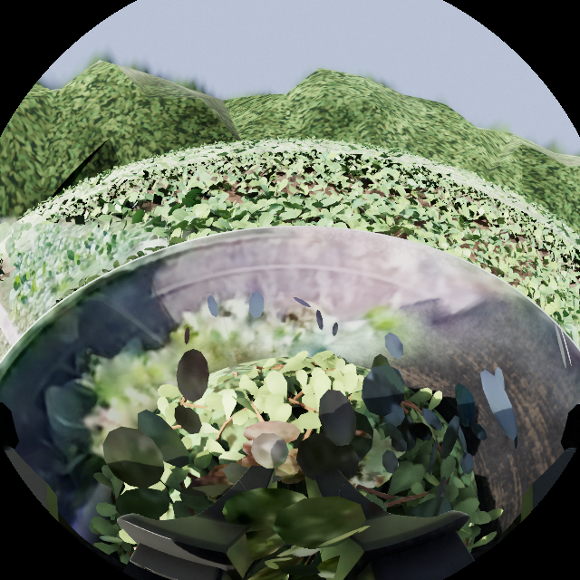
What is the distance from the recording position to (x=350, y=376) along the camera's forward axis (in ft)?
0.486

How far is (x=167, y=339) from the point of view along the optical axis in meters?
0.165

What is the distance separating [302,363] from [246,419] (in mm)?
70

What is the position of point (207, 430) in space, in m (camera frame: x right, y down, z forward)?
(-0.049, 0.084, 0.110)

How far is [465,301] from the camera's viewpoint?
12.5 centimetres

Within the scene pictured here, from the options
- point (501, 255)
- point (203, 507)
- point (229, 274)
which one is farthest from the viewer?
point (501, 255)

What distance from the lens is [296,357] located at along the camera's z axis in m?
0.179

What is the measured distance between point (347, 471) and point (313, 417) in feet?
0.156

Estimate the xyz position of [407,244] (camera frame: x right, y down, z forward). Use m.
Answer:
(0.082, -0.032, 0.142)

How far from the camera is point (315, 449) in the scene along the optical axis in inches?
2.66

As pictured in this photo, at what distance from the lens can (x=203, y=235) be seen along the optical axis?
862 millimetres

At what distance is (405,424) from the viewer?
0.088 metres

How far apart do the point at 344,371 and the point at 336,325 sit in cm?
3.5

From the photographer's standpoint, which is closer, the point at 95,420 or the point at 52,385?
the point at 52,385

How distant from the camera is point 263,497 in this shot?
0.036m

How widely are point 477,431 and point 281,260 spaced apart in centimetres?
17.0
